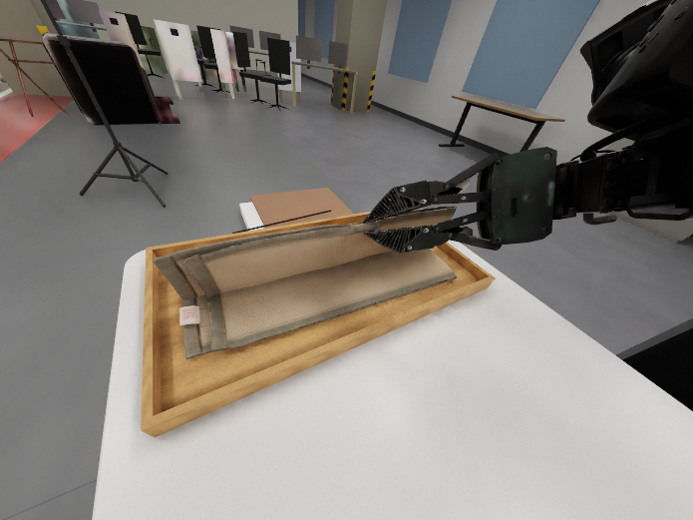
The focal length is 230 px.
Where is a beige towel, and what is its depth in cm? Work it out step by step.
Location: (265, 287)
Opposite edges: (303, 228), (324, 321)
Span in the image = sqrt((324 - 303)**2 + (321 - 228)**2) = 95 px
True span ~ 11.9 cm
Depth = focal length * true span / span in the image = 230 * 11.9 / 95 = 28.8 cm
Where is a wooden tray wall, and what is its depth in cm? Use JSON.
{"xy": [152, 360], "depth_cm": 22.2}
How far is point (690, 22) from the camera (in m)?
0.150
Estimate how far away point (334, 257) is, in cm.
32.9
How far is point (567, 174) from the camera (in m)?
0.200
